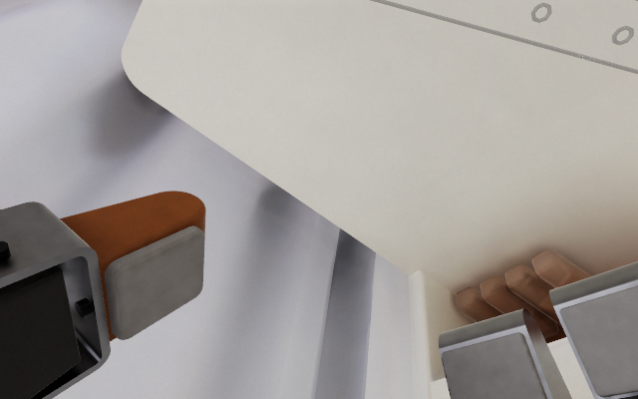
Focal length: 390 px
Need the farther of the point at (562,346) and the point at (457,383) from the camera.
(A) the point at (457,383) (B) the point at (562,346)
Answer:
B
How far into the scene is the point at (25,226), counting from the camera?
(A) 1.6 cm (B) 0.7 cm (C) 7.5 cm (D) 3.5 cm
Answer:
C
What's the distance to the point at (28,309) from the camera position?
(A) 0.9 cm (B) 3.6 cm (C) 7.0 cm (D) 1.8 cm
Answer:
C
